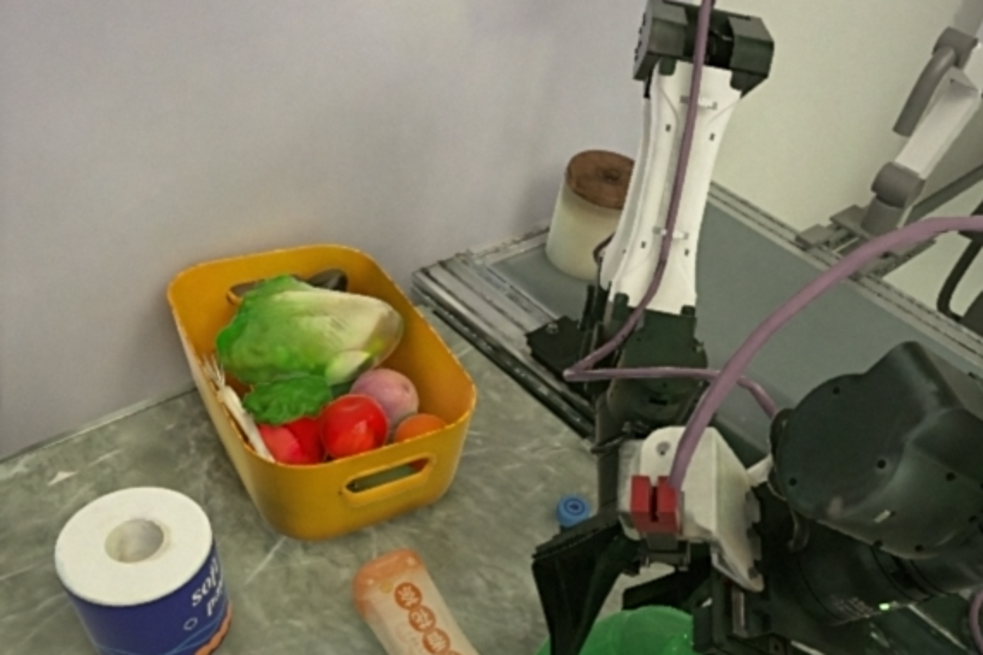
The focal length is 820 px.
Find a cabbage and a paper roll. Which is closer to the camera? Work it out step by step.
Cabbage: pixel (264, 318), depth: about 77.8 cm
Paper roll: pixel (145, 590), depth: about 56.1 cm
Compare the depths: 56.1 < 77.8
Closer: paper roll
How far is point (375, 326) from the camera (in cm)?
81.1
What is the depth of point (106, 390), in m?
0.84
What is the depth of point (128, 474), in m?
0.77
